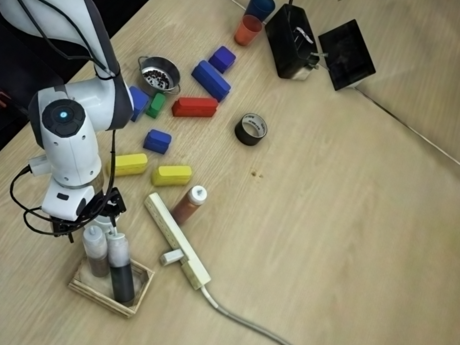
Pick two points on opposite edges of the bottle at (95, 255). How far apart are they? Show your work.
Actual size ≈ 4.6 cm
Edges: (87, 257), (108, 252)
Size in the image = √((108 − 87)² + (257 − 252)²) = 22 px
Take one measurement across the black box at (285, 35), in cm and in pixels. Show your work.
Actual size ≈ 15.0 cm
Edges: (269, 43), (310, 25)
Size in the image = √((310 − 269)² + (43 − 25)²) = 45 px
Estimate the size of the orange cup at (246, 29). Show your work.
Actual size ≈ 10.5 cm
Edges: (235, 41), (257, 18)
Size in the image = √((257 − 235)² + (41 − 18)²) = 32 px
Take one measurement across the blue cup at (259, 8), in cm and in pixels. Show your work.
Actual size ≈ 8.1 cm
Edges: (248, 3), (270, 13)
Size in the image = √((270 − 248)² + (13 − 3)²) = 24 px
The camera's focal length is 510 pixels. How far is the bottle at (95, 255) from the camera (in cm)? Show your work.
Depth = focal length × actual size ÷ size in the image = 510 × 4.6 ÷ 22 = 106.6 cm
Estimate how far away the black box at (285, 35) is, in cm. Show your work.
Depth = focal length × actual size ÷ size in the image = 510 × 15.0 ÷ 45 = 170.0 cm
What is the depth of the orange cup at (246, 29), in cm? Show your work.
Depth = focal length × actual size ÷ size in the image = 510 × 10.5 ÷ 32 = 167.3 cm
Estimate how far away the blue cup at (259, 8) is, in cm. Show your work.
Depth = focal length × actual size ÷ size in the image = 510 × 8.1 ÷ 24 = 172.1 cm
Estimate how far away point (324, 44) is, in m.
1.882
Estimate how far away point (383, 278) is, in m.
1.515
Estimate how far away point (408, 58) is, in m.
2.067
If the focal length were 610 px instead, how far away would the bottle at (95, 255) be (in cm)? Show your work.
Depth = focal length × actual size ÷ size in the image = 610 × 4.6 ÷ 22 = 127.5 cm
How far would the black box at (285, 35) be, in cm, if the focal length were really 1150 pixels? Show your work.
Depth = focal length × actual size ÷ size in the image = 1150 × 15.0 ÷ 45 = 383.3 cm
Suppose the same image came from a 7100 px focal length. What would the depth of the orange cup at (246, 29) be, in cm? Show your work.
Depth = focal length × actual size ÷ size in the image = 7100 × 10.5 ÷ 32 = 2329.7 cm
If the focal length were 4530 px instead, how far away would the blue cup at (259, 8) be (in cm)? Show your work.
Depth = focal length × actual size ÷ size in the image = 4530 × 8.1 ÷ 24 = 1528.9 cm
